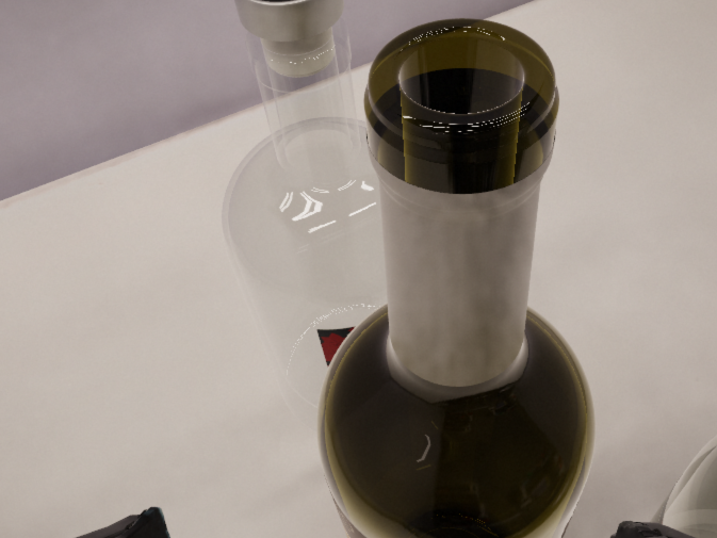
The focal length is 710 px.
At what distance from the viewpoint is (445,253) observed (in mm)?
114

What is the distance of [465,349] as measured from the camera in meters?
0.136

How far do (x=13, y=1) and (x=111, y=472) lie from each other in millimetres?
279

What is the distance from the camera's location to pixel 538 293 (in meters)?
0.427

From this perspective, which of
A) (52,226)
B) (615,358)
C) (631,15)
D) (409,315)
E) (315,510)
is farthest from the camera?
(631,15)

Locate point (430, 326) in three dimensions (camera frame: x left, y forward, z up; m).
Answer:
(-0.014, 0.132, -0.011)

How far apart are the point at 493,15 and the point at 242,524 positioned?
0.470m

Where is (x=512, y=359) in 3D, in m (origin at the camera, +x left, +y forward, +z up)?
(-0.032, 0.148, -0.019)

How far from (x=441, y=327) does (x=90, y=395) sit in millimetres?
336

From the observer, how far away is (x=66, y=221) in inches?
19.77

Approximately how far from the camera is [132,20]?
1.578ft

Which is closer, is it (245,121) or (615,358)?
(615,358)

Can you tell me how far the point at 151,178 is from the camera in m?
0.520

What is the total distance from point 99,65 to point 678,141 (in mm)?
401

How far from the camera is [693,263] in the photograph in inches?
16.88

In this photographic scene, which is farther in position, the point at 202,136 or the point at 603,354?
the point at 202,136

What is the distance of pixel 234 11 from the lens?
0.509 m
